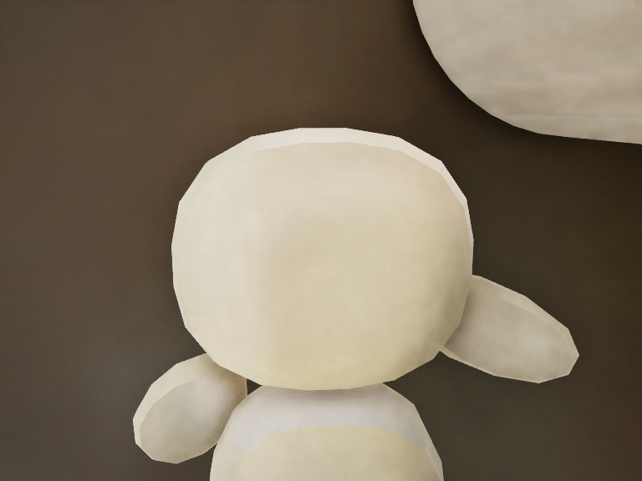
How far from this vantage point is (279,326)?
9.1 cm

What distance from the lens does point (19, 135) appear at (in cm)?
15.1

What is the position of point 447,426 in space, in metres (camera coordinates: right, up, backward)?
(0.035, -0.051, -0.173)

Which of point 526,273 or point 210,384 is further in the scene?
point 526,273

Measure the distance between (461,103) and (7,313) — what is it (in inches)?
4.93

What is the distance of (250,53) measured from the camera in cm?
15.0

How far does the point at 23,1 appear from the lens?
0.475ft

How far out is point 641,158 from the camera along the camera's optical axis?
16.1 cm

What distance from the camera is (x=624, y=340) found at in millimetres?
171

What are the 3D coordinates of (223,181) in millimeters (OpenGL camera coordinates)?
(-14, 9, -91)

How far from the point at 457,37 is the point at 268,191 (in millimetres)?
60

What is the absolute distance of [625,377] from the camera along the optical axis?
17.3 cm

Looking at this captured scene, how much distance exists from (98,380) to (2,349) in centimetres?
2.5

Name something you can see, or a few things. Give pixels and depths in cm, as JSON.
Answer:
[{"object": "small white figurine", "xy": [282, 230], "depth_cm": 8.8}]

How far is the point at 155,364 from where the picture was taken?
0.538ft

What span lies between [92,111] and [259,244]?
0.083 meters

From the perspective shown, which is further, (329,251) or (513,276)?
(513,276)

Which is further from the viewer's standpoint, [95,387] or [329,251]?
[95,387]
